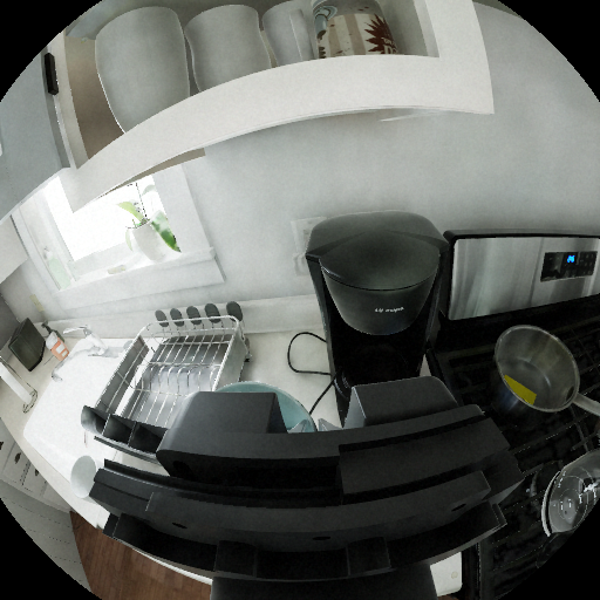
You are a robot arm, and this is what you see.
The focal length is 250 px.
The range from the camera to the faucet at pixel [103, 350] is 700 mm.
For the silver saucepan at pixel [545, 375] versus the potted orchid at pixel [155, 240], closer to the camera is the silver saucepan.
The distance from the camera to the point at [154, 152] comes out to 141 mm.
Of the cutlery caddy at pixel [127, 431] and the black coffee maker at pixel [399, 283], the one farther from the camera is the cutlery caddy.
